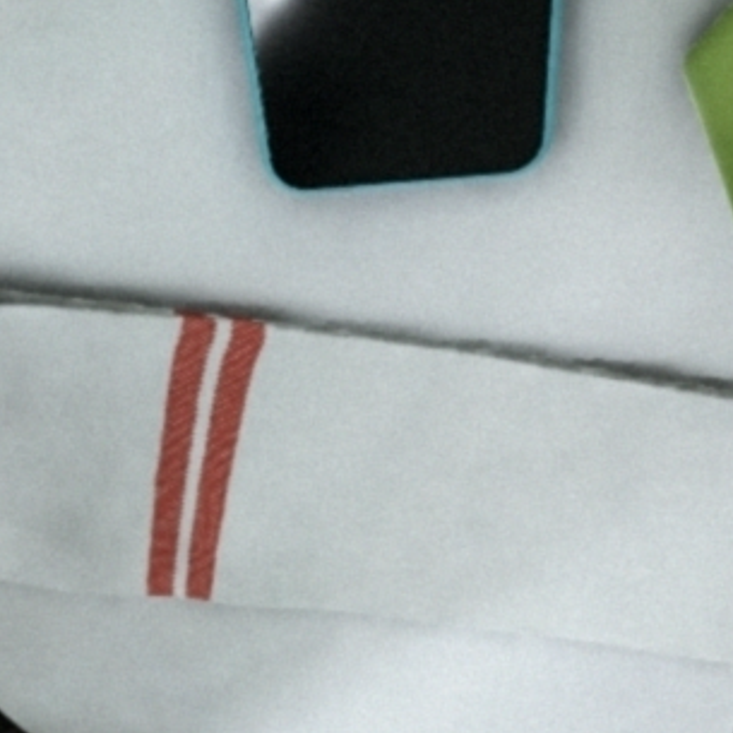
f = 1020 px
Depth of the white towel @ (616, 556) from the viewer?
~376 millimetres.
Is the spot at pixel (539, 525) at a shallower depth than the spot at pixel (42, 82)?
No.
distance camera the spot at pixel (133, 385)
~318 millimetres.
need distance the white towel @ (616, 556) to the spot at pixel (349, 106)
~206 millimetres.
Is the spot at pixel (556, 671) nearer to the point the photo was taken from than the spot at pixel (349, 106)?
No.
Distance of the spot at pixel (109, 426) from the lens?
~328 millimetres.
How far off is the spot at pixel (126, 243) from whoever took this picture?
~287 millimetres.
